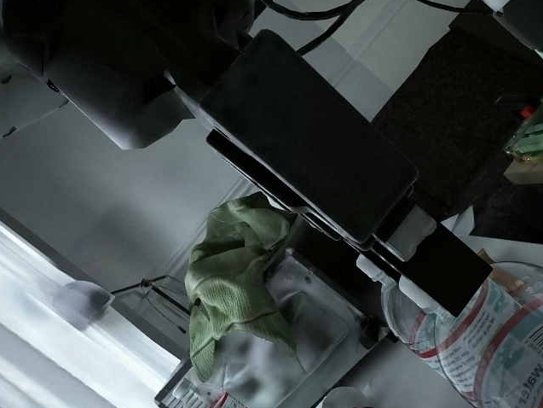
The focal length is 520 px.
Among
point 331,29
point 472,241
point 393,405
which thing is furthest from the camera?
point 472,241

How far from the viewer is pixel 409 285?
192 millimetres

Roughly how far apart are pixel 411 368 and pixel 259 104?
0.561m

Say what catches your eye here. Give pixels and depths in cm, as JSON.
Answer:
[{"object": "green towel", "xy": [228, 271], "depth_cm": 74.3}]

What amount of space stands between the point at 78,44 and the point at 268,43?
7.1 cm

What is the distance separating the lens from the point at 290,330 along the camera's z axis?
0.651m

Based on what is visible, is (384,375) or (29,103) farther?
(384,375)

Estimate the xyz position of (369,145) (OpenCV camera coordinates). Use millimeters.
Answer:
(26, -16, 139)

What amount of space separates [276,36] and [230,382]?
700mm

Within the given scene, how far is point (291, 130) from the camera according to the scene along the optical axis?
13.4cm

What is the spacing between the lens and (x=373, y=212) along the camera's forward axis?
5.57 inches

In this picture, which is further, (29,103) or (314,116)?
(29,103)

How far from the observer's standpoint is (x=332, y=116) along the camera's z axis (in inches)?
5.35

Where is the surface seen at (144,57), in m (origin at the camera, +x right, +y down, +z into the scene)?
(-0.038, -0.044, 0.165)

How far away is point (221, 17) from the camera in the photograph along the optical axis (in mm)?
177

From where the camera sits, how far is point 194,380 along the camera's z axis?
801mm

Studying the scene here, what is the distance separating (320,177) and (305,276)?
0.573m

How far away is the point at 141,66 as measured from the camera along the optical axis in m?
0.166
